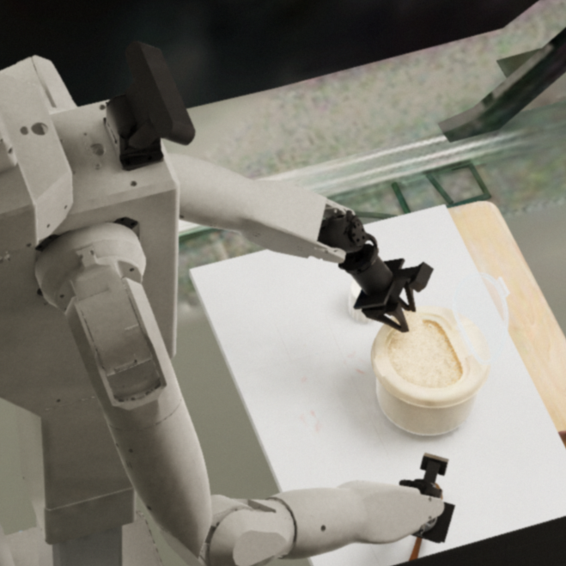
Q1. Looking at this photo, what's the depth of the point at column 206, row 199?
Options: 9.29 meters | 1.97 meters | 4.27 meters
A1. 4.27 meters

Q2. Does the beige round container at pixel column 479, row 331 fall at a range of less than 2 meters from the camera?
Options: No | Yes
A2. No

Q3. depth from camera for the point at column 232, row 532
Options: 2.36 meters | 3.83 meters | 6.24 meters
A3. 3.83 meters

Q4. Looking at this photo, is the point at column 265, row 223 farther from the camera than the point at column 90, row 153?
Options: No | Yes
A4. Yes

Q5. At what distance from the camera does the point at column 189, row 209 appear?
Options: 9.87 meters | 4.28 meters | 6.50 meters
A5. 4.28 meters

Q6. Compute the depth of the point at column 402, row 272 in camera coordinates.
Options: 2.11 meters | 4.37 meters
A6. 4.37 meters

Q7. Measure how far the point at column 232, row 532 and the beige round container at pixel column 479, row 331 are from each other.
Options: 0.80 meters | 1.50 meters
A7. 0.80 meters

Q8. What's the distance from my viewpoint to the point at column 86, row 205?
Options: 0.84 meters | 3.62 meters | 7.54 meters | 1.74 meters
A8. 3.62 meters

